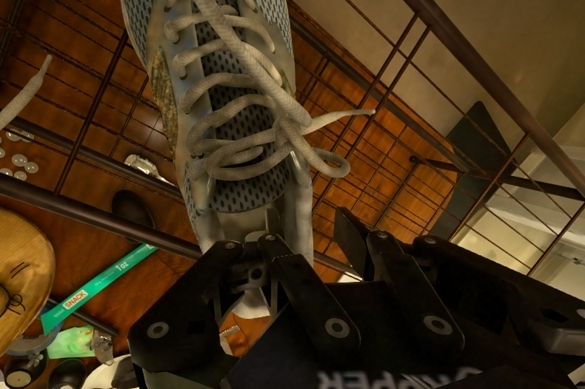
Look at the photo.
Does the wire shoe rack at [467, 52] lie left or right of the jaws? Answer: Right
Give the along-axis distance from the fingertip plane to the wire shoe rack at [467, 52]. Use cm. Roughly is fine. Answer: Approximately 12 cm
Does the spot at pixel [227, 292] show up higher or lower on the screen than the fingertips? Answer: Lower
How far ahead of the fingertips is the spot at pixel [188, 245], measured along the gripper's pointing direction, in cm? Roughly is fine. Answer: Approximately 6 cm
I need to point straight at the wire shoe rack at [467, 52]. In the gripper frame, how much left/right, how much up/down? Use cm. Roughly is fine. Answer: Right by 17 cm, up by 12 cm
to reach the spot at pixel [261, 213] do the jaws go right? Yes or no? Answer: No
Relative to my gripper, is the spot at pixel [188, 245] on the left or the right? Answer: Left
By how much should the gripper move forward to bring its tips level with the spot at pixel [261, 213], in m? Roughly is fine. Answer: Approximately 0.05 m
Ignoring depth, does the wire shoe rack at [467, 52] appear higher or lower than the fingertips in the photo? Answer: Higher
